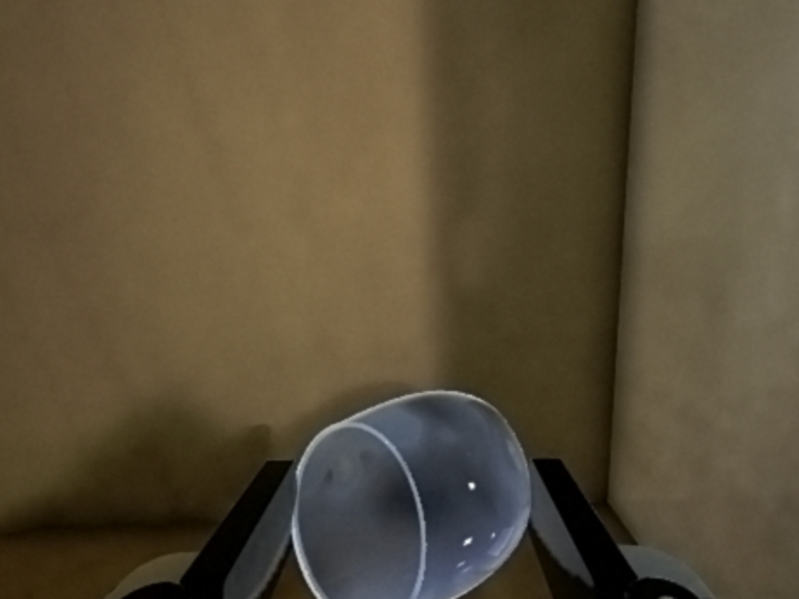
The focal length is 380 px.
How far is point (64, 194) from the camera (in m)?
0.129
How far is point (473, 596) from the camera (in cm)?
11.9
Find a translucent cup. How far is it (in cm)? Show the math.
Location: (388, 509)
Opposite edges: (297, 555), (523, 454)
Span in pixels = sqrt((523 - 297)^2 + (555 - 454)^2) = 248 px
Real span: about 5.8 cm
Depth = focal length * real span / span in pixels = 380 * 5.8 / 248 = 8.9 cm
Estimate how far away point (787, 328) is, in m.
0.077
